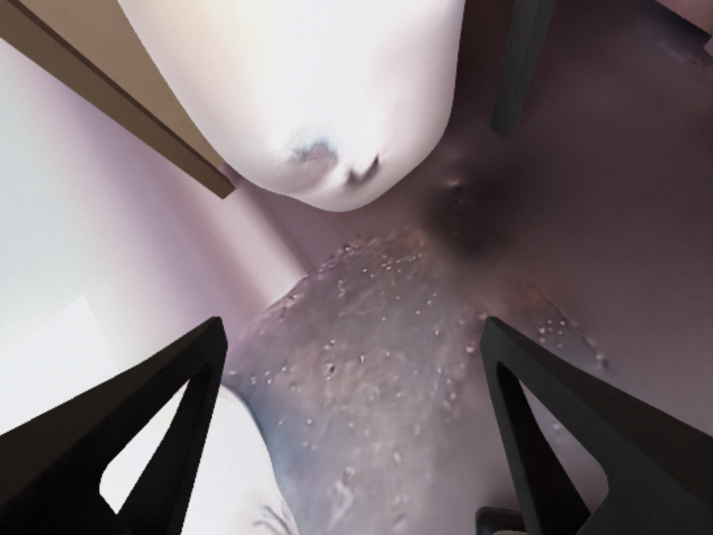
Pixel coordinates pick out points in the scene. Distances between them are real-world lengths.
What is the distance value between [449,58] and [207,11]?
428 millimetres

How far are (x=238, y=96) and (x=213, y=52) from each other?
0.051 meters

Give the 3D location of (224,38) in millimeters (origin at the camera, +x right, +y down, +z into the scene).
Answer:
(-134, -234, 365)

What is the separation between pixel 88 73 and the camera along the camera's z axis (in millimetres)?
610

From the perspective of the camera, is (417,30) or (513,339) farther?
(417,30)

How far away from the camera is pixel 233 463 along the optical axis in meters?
0.702

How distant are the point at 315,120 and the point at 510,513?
0.722 metres

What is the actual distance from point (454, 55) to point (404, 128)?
14.6cm

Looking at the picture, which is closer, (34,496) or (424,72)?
(34,496)

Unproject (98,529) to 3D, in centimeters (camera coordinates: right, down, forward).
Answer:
(-4.8, 4.8, 6.8)

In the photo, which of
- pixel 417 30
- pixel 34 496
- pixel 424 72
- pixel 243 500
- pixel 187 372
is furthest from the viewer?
pixel 243 500

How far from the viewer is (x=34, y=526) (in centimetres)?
5.5

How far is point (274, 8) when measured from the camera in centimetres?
35.7

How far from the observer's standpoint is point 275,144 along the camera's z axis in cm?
48.5

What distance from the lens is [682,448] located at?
62 millimetres

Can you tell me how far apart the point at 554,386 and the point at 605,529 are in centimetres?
2.7

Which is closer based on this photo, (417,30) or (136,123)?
(417,30)

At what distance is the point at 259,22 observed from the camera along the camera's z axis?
362 millimetres

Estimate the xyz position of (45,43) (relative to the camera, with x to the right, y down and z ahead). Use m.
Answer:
(-0.475, -0.343, 0.547)

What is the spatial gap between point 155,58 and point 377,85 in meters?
0.319

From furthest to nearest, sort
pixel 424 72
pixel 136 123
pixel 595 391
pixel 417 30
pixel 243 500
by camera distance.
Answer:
pixel 136 123
pixel 243 500
pixel 424 72
pixel 417 30
pixel 595 391

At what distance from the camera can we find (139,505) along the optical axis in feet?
0.311

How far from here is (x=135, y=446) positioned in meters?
0.679
